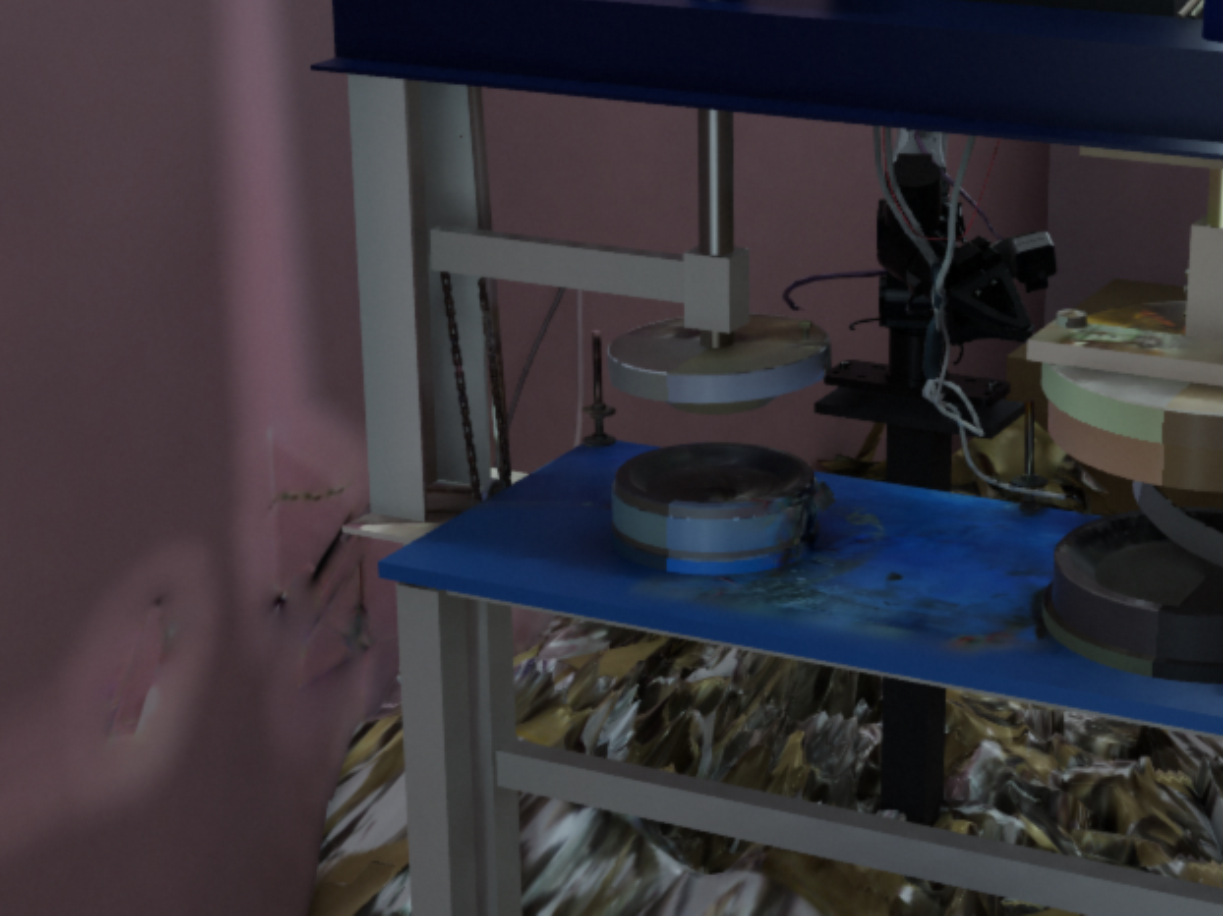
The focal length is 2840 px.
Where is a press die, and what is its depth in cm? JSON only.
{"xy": [663, 348], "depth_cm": 271.8}
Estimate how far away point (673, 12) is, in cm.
257.7
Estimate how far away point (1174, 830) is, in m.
3.413
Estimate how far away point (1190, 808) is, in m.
3.444
